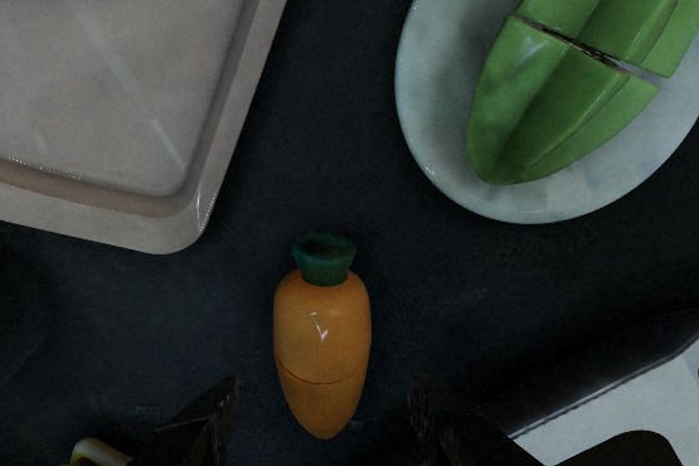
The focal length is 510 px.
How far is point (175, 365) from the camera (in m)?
0.209
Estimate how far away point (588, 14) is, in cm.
12.8
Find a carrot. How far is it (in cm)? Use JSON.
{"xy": [329, 393], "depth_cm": 17.3}
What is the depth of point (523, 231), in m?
0.188
